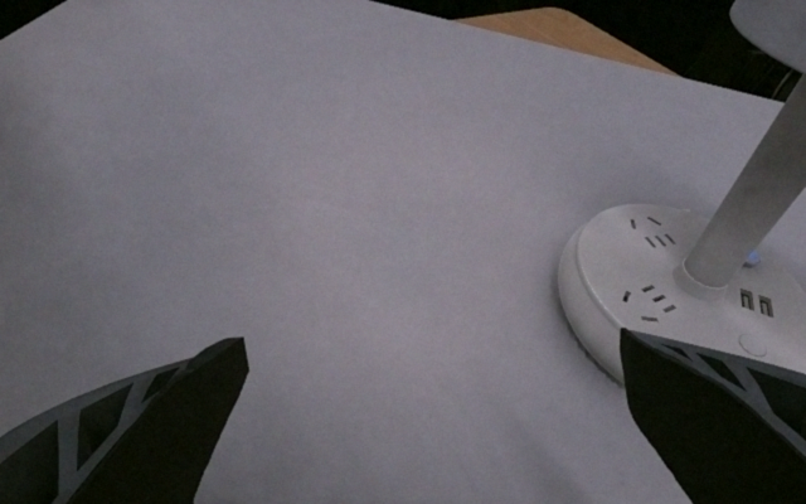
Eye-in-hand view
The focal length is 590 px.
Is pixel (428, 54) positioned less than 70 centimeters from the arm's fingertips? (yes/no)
Yes.
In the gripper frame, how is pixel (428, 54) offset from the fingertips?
Right 1.0 centimeters / up 5.6 centimeters / forward 38.0 centimeters.
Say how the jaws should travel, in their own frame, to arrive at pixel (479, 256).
Right 3.1 centimeters / down 3.7 centimeters / forward 17.7 centimeters.
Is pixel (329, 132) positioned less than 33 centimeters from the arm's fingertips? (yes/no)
Yes.
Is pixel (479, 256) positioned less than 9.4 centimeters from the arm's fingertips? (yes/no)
No.
